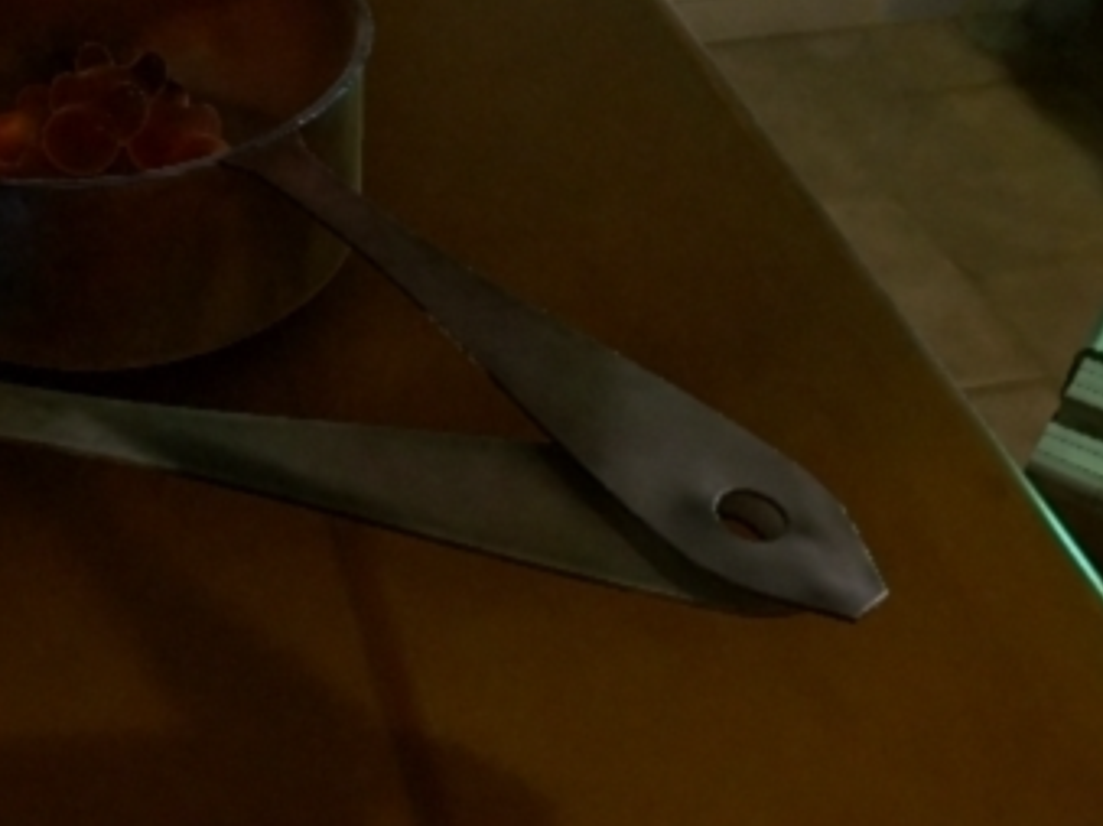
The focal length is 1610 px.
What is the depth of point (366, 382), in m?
0.207
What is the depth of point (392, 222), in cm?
17.7
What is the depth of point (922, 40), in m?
1.970
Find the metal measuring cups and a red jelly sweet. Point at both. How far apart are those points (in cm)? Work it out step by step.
Metal measuring cups: at (213, 255), depth ≈ 19.4 cm
Red jelly sweet: at (86, 108), depth ≈ 21.6 cm
Offset in the image plane ≈ 2.8 cm
Depth offset = 21.6 − 19.4 = 2.2 cm
Straight-line distance = √(offset in the image plane² + depth offset²) = √(2.8² + 2.2²) = 3.6 cm
